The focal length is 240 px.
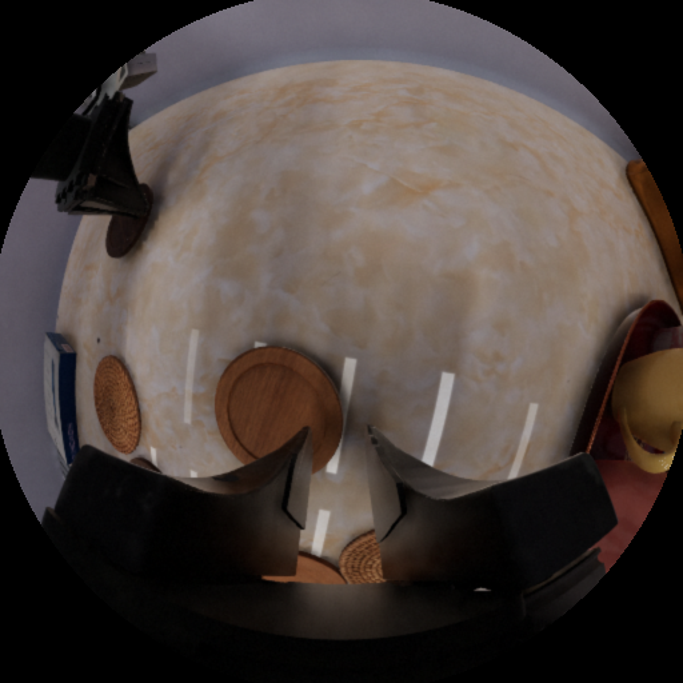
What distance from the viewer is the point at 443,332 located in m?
0.141

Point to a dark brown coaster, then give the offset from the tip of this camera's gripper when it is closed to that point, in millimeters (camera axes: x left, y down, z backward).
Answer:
(119, 230), offset (250, -168, -48)

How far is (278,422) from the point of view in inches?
5.76

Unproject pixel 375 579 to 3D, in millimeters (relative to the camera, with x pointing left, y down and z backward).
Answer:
(-28, 198, -131)

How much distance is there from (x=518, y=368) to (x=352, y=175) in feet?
0.598

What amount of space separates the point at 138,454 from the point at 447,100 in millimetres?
493

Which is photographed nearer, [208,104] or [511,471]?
[511,471]

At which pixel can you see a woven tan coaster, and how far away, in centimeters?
(118,420), 17.1 centimeters

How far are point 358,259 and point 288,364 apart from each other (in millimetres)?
80

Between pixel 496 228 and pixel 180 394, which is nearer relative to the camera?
pixel 496 228

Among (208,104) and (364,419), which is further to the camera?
(208,104)

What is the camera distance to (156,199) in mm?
183

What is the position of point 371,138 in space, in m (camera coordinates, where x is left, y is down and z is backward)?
(-0.025, -0.171, -0.153)

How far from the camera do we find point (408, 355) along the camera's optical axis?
14.4 cm

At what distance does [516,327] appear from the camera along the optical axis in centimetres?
13.4

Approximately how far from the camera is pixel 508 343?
0.135m

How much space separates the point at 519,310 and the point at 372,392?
11.6 centimetres

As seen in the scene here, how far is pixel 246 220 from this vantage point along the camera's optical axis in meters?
0.163

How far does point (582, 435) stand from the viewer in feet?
0.359
